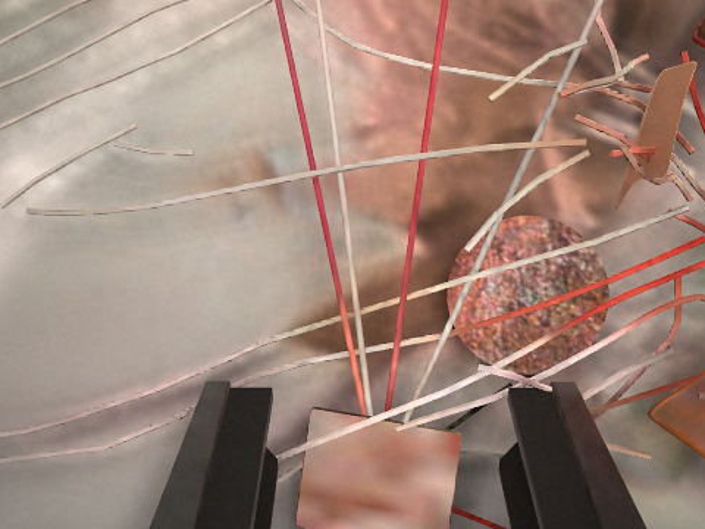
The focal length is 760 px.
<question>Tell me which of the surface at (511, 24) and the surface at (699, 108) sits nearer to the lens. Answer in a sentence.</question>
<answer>Looking at the surface at (511, 24) and the surface at (699, 108), what sits nearer the lens is the surface at (699, 108).</answer>
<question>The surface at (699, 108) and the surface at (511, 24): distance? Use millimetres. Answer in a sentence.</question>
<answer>distance from the surface at (699, 108) to the surface at (511, 24) is roughly 51 mm</answer>
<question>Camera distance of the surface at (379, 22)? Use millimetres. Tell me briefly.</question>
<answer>The surface at (379, 22) is at a depth of 174 mm.</answer>
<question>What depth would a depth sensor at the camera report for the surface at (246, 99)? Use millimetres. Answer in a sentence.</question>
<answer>From where the picture was taken, the surface at (246, 99) is about 171 mm away.</answer>
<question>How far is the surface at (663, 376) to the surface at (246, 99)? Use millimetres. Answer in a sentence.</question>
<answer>The distance of the surface at (663, 376) from the surface at (246, 99) is about 107 mm.</answer>
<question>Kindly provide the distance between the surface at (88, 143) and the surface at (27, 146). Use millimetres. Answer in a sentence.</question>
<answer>Measured in 3D, the distance from the surface at (88, 143) to the surface at (27, 146) is 14 mm.</answer>
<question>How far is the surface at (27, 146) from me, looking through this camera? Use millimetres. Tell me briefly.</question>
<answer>The surface at (27, 146) sits 169 mm from the camera.</answer>
